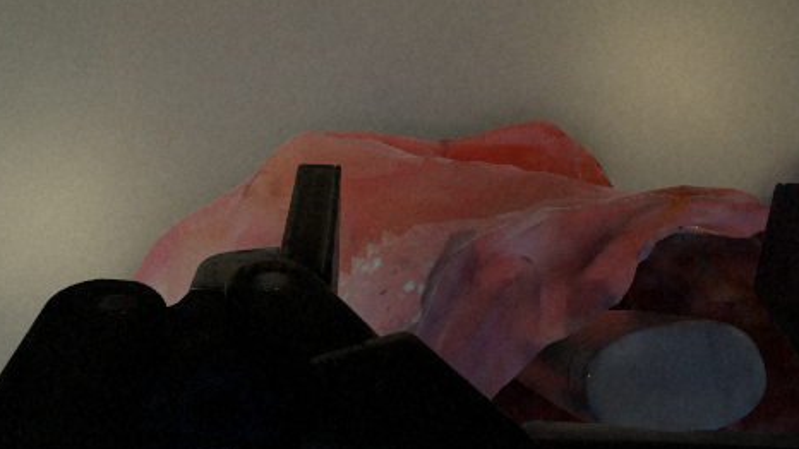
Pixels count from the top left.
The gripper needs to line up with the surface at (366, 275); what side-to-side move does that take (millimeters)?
31 mm to the left, more or less.
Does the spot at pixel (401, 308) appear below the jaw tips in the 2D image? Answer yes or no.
Yes.
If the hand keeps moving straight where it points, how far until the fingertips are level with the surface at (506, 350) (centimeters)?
About 0.7 cm, forward only.
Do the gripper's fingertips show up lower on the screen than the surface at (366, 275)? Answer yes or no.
No.
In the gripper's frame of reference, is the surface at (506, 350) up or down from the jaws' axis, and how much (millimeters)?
You'd move 35 mm down.
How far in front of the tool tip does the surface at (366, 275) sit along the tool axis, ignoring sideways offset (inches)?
Estimated 2.2 in.
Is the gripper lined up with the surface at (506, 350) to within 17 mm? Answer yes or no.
no
